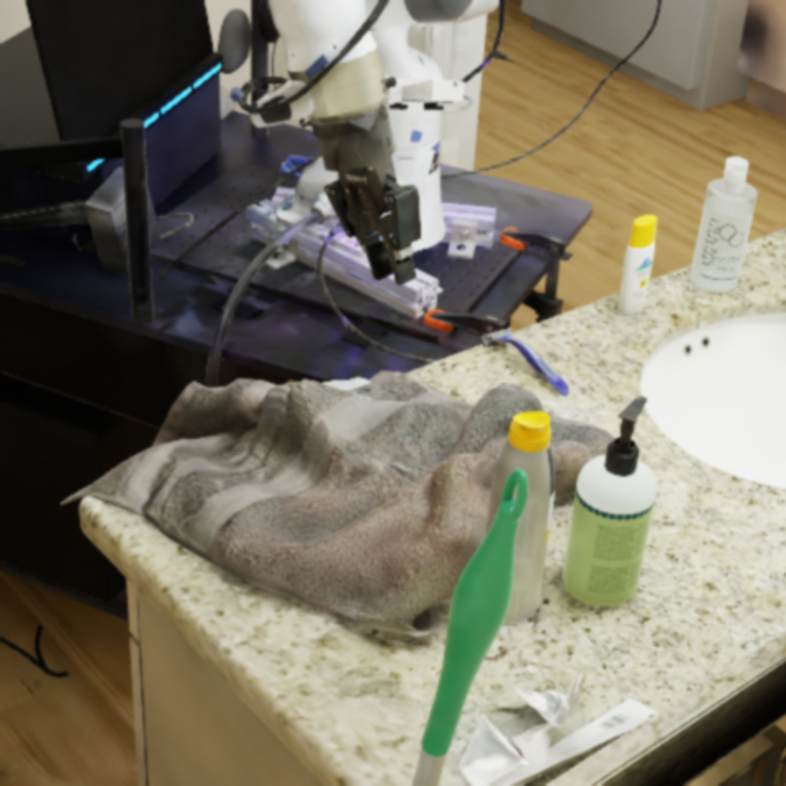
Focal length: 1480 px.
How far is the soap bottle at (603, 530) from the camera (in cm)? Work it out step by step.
Physical span ≈ 6.6 cm
Endpoints: (570, 525), (646, 538)
Span in the image = sqrt((646 - 570)^2 + (538 - 525)^2) = 77 px
Depth = focal length * physical span / span in the image = 1480 * 6.6 / 77 = 126.9 cm
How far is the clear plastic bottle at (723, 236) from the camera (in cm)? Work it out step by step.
Physical span ≈ 5.6 cm
Endpoints: (699, 231), (746, 241)
Span in the image = sqrt((746 - 699)^2 + (241 - 231)^2) = 48 px
Depth = focal length * physical span / span in the image = 1480 * 5.6 / 48 = 172.7 cm
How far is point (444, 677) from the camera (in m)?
0.90
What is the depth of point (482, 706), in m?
1.16
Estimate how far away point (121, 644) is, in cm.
233.5
